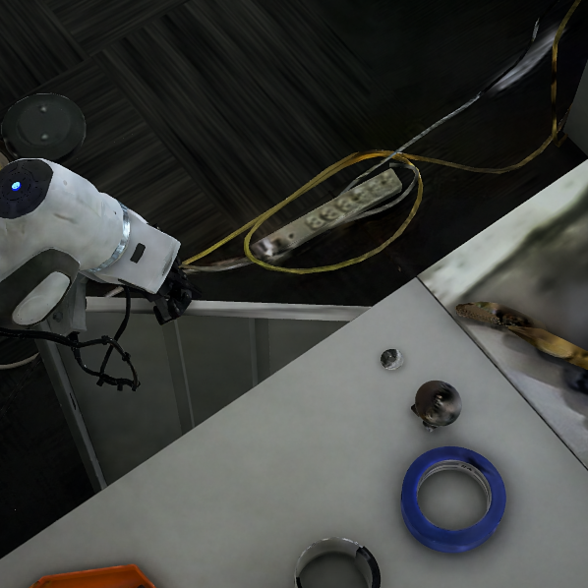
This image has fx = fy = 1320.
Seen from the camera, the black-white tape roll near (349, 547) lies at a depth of 1.4 meters.
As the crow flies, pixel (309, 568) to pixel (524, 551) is 0.2 meters.
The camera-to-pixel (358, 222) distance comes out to 2.8 meters.
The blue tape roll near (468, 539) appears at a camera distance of 1.4 meters.
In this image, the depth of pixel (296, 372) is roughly 1.5 meters.
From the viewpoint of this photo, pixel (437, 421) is 1.4 meters away.
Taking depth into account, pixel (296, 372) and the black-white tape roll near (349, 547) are 0.2 meters apart.
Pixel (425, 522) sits 1.4 meters from the camera.
